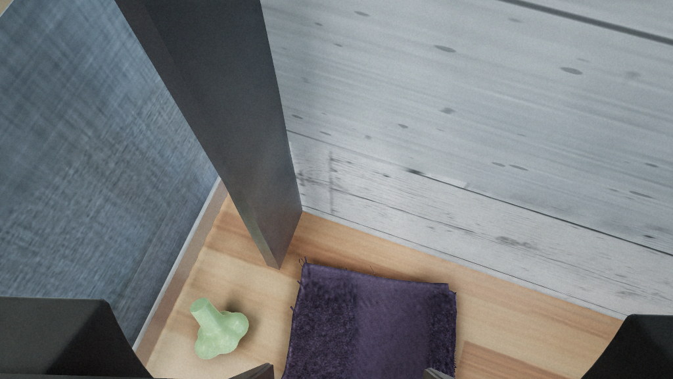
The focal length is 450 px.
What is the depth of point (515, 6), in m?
0.11
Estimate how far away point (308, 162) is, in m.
0.25
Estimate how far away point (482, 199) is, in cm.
21.2
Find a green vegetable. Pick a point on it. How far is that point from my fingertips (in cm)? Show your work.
Where the fingertips would meet: pixel (348, 376), depth: about 15.5 cm
Green vegetable: pixel (225, 334), depth: about 27.5 cm
Ahead = object depth - fingertip depth = 27.5 - 15.5 = 12.0 cm
Right of the fingertips: about -7.1 cm
Down from the fingertips: about 2.4 cm
Distance = sqrt(ahead^2 + right^2 + down^2) = sqrt(12.0^2 + (-7.1)^2 + 2.4^2) = 14.1 cm
